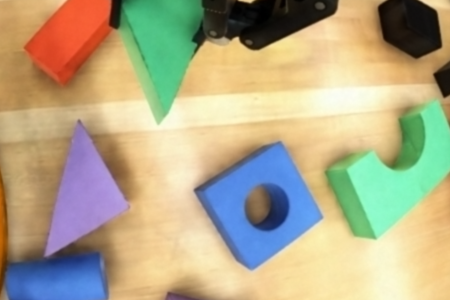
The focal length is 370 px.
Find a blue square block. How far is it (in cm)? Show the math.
Position in the image: (285, 209)
Edges: (219, 232), (302, 180)
Apparent size = √((302 - 219)² + (232 - 180)²) = 98 px
Physical size ≈ 7.9 cm
Depth = focal length × physical size / apparent size = 370 × 7.9 / 98 = 29.8 cm
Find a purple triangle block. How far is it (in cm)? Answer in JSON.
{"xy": [100, 191], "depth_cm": 25.1}
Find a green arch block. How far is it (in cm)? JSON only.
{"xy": [381, 201], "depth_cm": 30.1}
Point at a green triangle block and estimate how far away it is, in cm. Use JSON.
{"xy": [149, 44], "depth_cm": 19.6}
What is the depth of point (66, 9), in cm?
26.8
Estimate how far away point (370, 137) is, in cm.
35.2
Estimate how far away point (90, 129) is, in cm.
29.3
